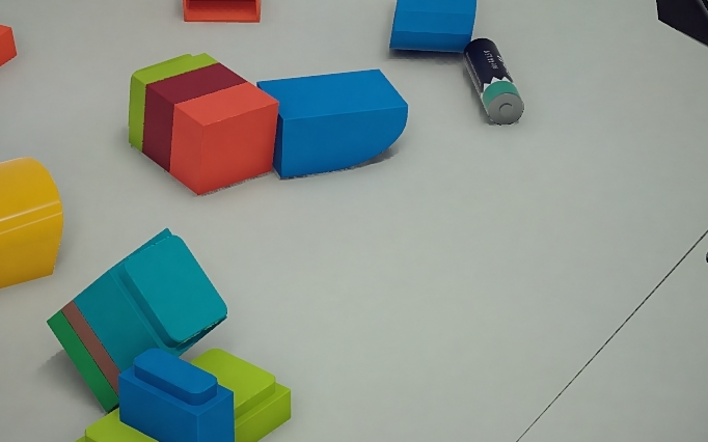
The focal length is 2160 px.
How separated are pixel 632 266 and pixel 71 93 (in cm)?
23.9

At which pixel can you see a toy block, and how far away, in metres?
(173,410), 0.618 metres

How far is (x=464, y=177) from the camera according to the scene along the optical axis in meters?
0.791

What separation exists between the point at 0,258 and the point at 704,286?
0.774 feet

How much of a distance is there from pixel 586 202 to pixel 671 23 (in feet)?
1.003

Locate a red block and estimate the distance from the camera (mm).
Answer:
[221, 125], 759 mm

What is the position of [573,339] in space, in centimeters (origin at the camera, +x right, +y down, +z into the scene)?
(7.1, 3.9, 70.0)

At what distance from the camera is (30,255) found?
0.721 metres

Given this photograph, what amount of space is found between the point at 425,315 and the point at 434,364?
2.8cm

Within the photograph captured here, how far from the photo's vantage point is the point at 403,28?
85.8 centimetres

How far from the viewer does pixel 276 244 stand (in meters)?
0.749

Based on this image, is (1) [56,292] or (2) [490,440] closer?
(2) [490,440]

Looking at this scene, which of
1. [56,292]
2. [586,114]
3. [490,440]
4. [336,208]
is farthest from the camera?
[586,114]

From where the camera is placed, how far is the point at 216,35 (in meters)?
0.890

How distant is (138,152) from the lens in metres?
0.804

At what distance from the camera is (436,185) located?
786 millimetres

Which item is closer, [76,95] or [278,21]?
[76,95]

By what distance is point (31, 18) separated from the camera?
90.1 centimetres

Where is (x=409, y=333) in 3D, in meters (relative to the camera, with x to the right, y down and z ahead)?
(0.018, 0.037, 0.702)

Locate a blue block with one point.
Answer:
(318,111)
